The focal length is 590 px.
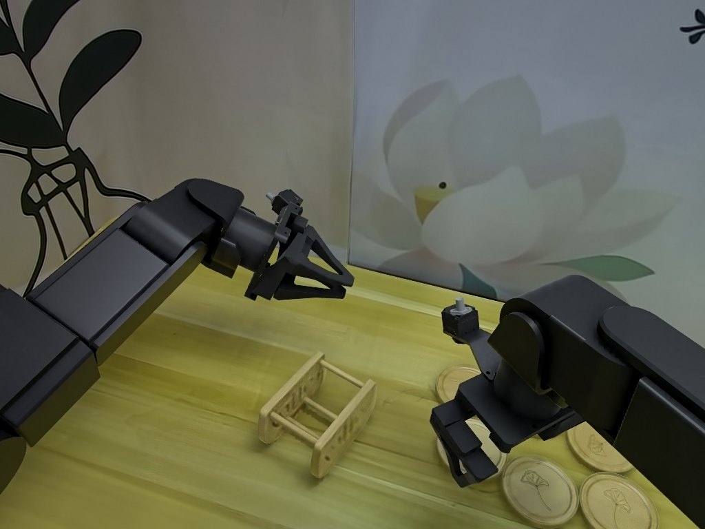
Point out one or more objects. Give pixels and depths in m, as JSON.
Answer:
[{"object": "light wooden coaster holder", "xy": [273, 418], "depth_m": 0.596}]

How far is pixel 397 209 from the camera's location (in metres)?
0.80

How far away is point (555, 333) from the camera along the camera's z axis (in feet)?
1.30

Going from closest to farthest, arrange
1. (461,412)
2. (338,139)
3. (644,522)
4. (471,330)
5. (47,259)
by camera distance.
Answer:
(461,412)
(471,330)
(644,522)
(338,139)
(47,259)

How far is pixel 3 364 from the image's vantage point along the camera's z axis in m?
0.44

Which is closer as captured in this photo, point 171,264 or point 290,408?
point 171,264

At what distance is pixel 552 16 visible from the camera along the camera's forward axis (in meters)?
0.61

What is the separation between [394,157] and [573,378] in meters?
0.43

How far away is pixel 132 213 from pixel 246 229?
0.11 metres

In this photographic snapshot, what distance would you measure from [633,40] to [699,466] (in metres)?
0.45

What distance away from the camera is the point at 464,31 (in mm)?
638

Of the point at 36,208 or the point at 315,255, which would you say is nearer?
the point at 36,208

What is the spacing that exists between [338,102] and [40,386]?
1.489ft

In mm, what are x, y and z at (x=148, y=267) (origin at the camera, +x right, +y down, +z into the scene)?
(-185, 3, 532)

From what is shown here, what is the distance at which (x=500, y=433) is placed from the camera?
0.45 m

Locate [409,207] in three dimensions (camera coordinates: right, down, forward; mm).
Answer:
(78, -77, 795)

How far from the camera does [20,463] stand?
47.6cm

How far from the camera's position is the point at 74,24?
731 millimetres
